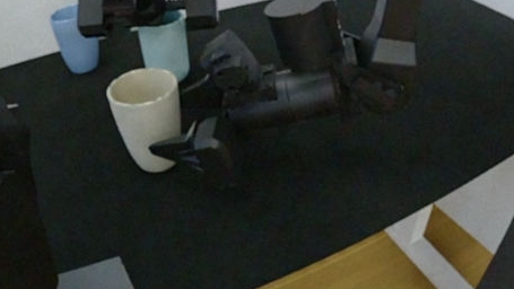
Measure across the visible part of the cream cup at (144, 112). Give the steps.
Real size ~ 12.1 cm
Opposite edges: (140, 68), (151, 171)
Size in pixels = sqrt((151 - 140)**2 + (171 - 68)**2) = 104 px
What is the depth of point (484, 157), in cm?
49.1
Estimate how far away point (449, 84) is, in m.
0.635
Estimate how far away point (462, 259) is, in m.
1.121
